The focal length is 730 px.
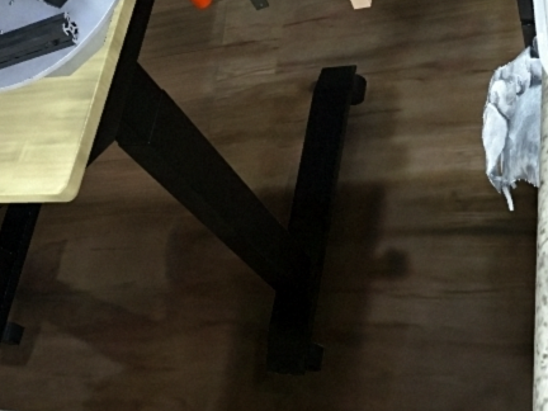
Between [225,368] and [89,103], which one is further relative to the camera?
[225,368]

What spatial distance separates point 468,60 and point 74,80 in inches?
40.38

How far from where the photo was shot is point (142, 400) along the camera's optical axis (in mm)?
1495

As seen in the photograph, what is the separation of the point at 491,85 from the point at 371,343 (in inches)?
33.39

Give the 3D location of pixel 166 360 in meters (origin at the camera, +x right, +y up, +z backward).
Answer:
(-0.226, -0.328, -1.515)

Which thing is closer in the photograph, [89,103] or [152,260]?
[89,103]

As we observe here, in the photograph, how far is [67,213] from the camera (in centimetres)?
182.9

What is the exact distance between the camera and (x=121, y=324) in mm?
1607

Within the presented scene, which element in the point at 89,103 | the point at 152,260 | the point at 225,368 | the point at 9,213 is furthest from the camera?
the point at 9,213

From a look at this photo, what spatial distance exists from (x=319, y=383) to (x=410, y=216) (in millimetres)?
373

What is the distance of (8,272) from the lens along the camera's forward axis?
1.70m

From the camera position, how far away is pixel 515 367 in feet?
4.03

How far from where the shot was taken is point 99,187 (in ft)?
5.99

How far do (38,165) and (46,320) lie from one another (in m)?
1.08

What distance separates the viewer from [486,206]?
138.7 centimetres

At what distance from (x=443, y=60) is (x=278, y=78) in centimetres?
38.6

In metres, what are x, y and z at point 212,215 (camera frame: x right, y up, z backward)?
(-0.090, -0.016, -1.073)

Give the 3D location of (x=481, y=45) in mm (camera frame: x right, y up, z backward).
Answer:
(432, 331, -1560)

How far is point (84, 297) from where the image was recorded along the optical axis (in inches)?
66.32

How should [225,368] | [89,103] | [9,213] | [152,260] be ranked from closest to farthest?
[89,103]
[225,368]
[152,260]
[9,213]

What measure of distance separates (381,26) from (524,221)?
0.60 meters

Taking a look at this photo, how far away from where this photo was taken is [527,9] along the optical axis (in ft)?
3.92
